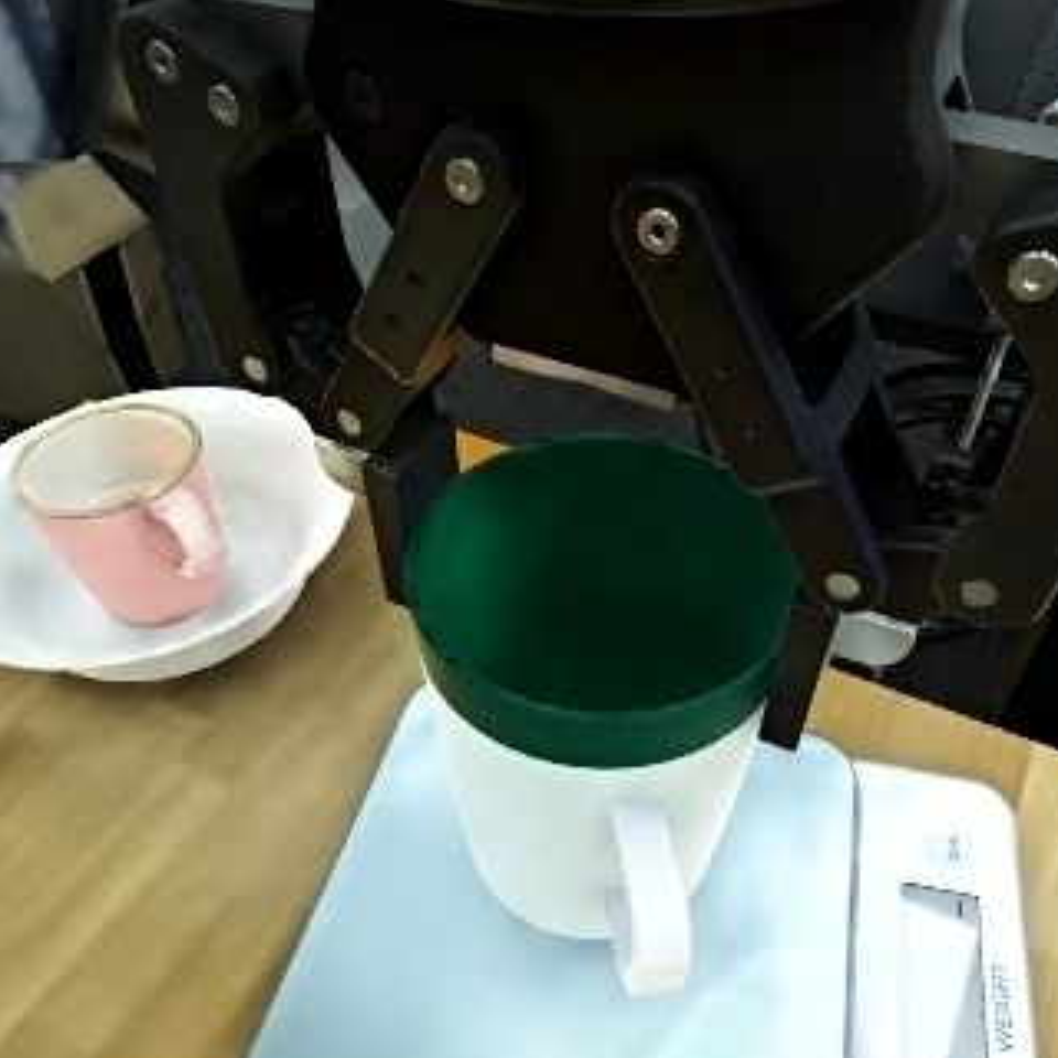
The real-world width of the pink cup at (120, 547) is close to 6.3 centimeters.
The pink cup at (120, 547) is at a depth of 33.2 centimeters.
